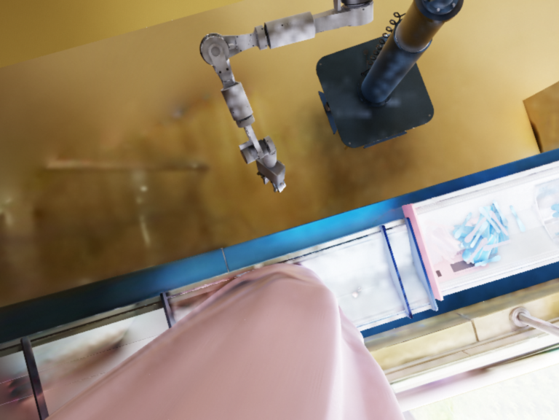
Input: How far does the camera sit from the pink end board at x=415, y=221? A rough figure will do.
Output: 1.5 m.
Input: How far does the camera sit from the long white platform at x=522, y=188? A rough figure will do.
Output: 1.5 m.
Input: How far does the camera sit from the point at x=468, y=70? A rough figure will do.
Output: 2.3 m.
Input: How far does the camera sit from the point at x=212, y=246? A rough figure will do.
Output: 2.2 m.
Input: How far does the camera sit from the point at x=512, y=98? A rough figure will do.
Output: 2.3 m.
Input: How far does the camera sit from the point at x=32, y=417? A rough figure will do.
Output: 1.5 m.
